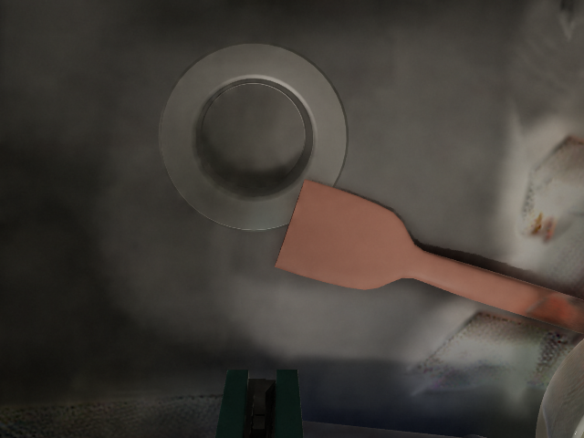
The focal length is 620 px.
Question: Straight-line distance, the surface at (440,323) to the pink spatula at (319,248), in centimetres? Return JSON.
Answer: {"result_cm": 7}

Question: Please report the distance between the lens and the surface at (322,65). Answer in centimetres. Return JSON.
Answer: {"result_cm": 28}

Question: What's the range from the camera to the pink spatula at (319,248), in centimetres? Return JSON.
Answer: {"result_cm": 29}

